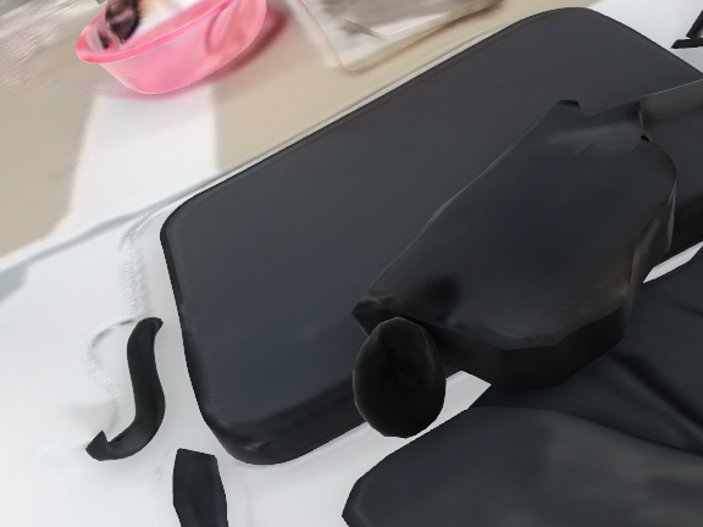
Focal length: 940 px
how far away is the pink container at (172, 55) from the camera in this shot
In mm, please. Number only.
1111
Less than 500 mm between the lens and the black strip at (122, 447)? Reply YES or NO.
NO
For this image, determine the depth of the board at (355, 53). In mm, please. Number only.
1030
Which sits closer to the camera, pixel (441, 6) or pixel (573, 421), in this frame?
pixel (573, 421)
